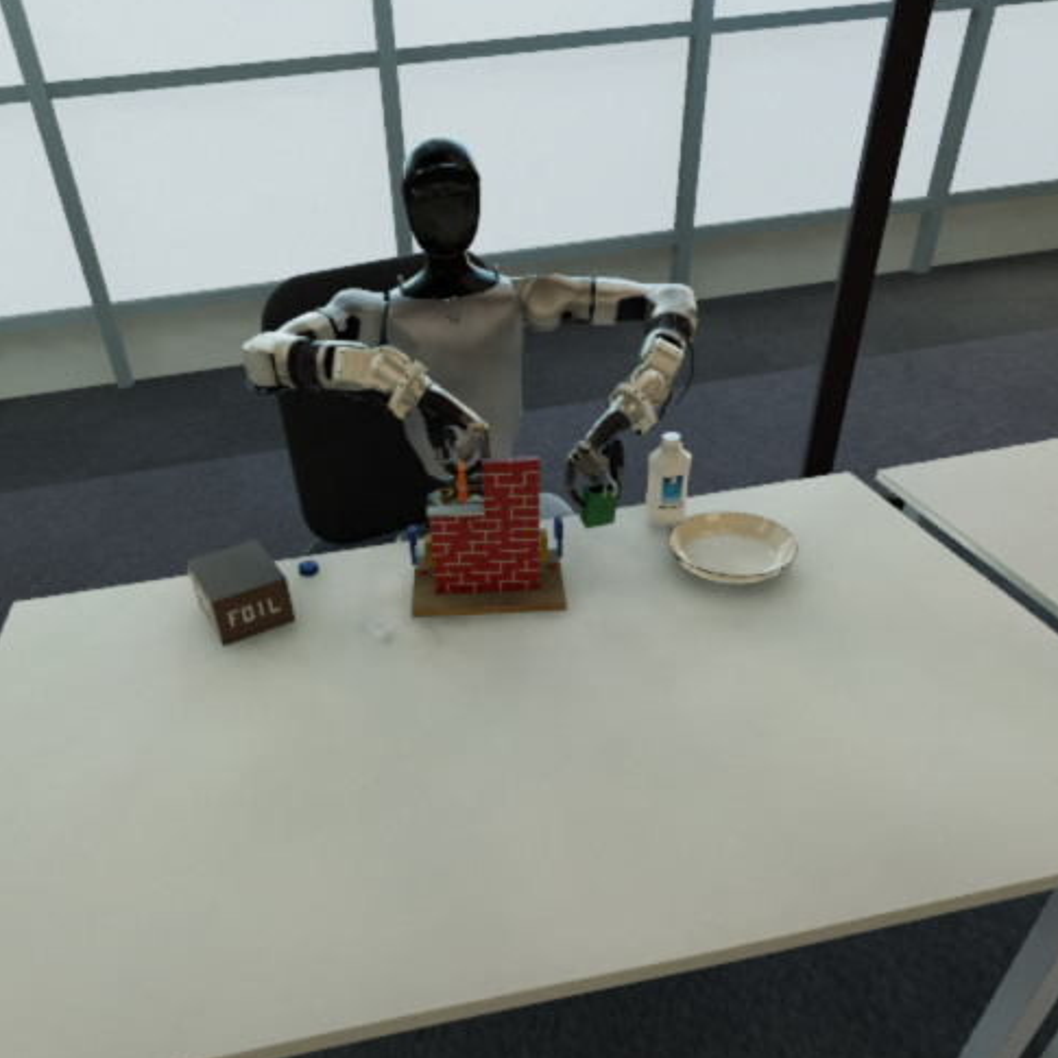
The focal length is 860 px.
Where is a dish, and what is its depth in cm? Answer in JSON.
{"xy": [736, 552], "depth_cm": 129.7}
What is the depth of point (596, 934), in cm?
81.1
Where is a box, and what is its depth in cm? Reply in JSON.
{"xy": [249, 605], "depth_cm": 119.7}
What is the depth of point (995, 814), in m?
0.890
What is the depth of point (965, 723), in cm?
99.7
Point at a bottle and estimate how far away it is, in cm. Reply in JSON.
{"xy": [662, 502], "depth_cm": 136.3}
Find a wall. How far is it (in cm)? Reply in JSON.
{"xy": [478, 570], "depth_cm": 122.8}
